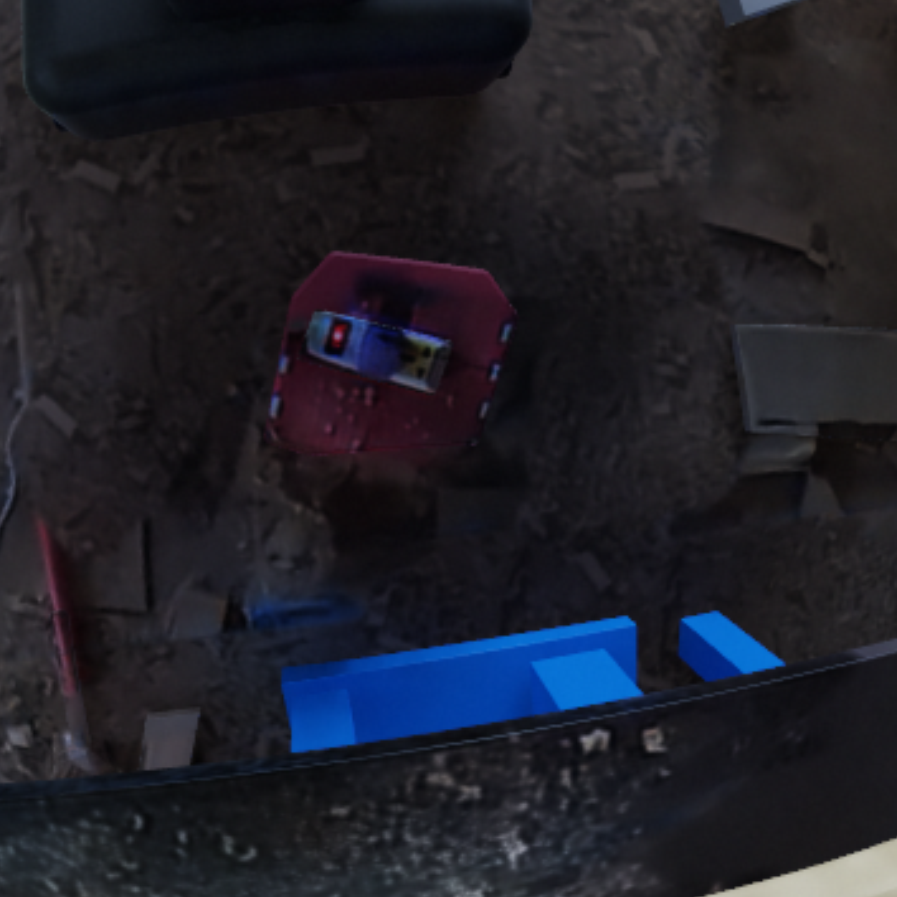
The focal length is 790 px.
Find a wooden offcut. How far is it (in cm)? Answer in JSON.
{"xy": [829, 404], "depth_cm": 98.4}
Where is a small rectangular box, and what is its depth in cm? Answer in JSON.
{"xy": [388, 350], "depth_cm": 68.2}
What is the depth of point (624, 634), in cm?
101.2
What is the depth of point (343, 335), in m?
0.670
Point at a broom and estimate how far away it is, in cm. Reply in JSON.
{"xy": [74, 761], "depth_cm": 95.7}
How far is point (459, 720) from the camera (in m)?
1.001
